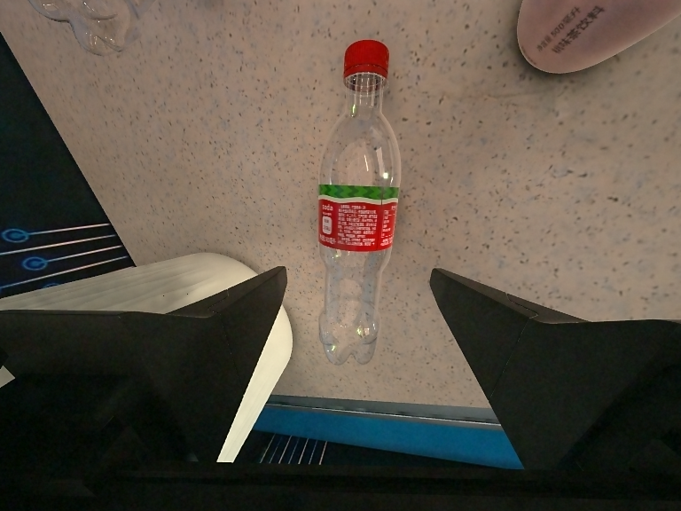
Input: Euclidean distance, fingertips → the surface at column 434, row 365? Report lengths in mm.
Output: 186 mm
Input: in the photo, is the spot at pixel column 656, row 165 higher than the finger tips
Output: yes
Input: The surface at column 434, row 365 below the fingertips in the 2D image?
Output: yes
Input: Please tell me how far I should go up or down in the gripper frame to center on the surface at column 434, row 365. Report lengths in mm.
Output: down by 148 mm
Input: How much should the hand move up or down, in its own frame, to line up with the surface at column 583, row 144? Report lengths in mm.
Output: up by 70 mm
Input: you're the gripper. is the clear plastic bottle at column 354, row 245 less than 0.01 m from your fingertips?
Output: no
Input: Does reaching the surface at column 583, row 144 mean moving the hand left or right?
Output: right
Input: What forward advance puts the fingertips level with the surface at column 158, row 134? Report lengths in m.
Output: 0.172 m
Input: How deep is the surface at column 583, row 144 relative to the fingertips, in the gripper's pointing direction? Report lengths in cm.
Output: 6.1 cm
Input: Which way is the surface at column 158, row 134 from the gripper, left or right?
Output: left
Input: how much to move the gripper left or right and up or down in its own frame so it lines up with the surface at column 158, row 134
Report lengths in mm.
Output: left by 228 mm / up by 92 mm
